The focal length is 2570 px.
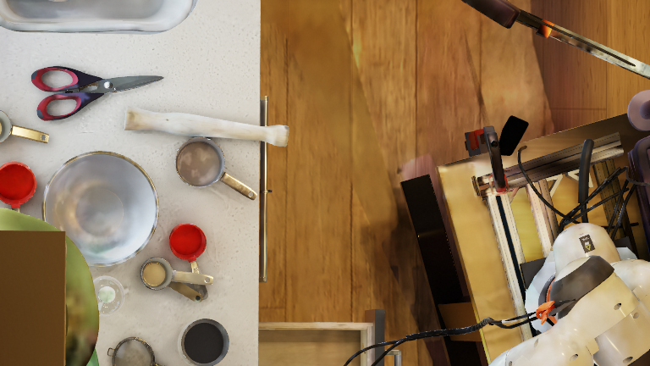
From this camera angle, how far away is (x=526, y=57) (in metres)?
5.440

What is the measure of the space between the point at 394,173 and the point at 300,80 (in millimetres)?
279

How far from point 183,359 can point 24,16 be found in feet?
2.378

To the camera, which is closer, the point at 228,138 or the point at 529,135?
the point at 228,138

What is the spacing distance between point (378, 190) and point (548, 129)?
1.266 feet

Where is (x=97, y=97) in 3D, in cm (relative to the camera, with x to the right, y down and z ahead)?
(-39.1, -14.8, 441.5)

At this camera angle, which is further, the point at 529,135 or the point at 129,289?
the point at 529,135

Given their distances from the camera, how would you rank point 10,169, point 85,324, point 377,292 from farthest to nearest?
point 377,292 > point 10,169 > point 85,324

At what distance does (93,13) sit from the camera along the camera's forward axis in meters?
4.657

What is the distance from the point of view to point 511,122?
181.81 inches

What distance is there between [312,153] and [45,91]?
1067mm

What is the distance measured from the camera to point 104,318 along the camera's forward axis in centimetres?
440.4

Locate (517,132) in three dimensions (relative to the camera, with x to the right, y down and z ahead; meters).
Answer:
(0.346, -0.090, 4.610)

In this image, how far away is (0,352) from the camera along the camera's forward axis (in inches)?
124.49

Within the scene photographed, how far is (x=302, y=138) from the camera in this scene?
538.1 cm

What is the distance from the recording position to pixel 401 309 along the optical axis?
537.7cm

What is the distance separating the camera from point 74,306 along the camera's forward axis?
3761mm

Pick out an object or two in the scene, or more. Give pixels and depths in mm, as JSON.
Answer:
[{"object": "scissors", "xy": [102, 84], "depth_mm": 4422}, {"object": "smallest steel measuring cup", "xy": [155, 269], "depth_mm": 4412}, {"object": "whitish rolling pin", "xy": [180, 121], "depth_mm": 4401}, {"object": "tall steel cup", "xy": [206, 352], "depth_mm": 4417}, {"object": "steel mixing bowl", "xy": [107, 198], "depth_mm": 4418}]
